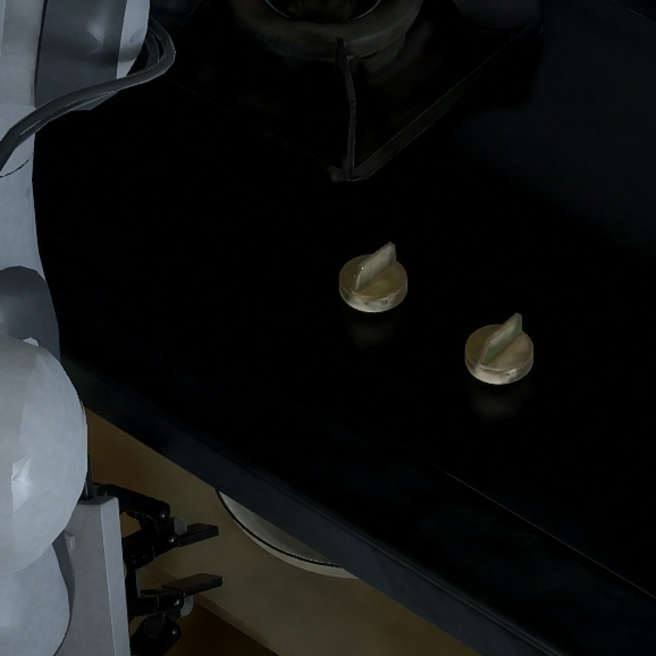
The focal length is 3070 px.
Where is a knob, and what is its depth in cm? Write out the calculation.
Pixel: (503, 348)
Edge pixels: (466, 367), (531, 340)
Span in the image = sqrt((531 - 466)**2 + (367 - 340)**2) = 70 px
Physical span ~ 4.1 cm
Depth = focal length * physical span / span in the image = 3070 * 4.1 / 70 = 179.8 cm
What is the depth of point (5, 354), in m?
1.25
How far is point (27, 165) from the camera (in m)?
1.65
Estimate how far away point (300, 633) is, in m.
2.04
